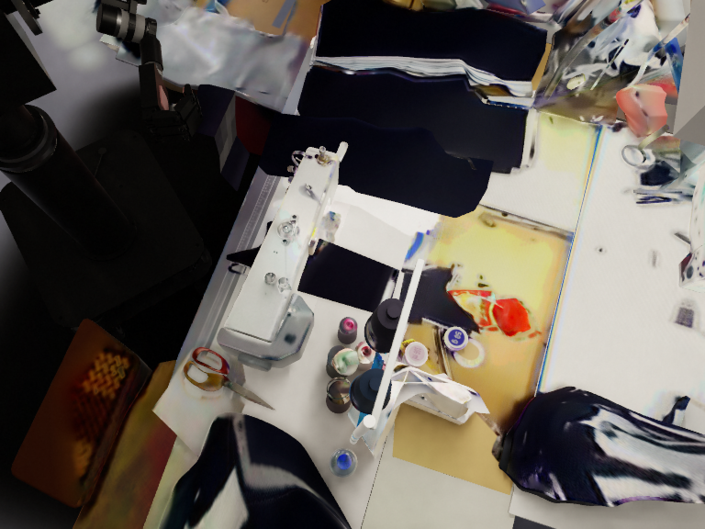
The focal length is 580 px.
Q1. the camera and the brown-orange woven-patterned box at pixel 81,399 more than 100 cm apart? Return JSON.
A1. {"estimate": true}

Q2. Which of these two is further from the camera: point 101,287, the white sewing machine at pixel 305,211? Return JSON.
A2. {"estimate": "point 101,287"}

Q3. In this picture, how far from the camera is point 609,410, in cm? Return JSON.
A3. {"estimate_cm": 141}

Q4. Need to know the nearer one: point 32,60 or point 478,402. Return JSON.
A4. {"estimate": "point 32,60"}

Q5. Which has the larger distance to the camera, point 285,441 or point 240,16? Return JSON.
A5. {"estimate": "point 240,16"}

